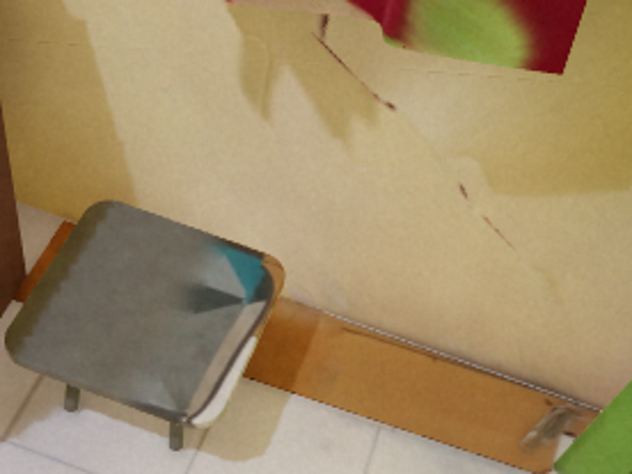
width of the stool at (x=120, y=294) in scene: 1.2 ft.
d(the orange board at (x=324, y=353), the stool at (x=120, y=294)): 1.4 ft.
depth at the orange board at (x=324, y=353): 6.4 ft.
